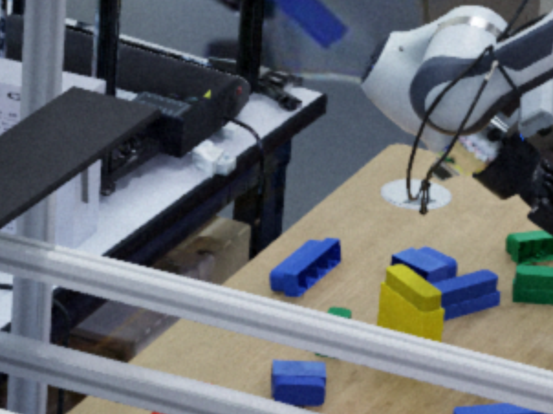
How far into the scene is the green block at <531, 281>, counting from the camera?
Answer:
4.87 m
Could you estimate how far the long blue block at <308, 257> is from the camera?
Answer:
4.88 m
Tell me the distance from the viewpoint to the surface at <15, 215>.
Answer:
3.67 m
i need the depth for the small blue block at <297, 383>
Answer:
4.57 m
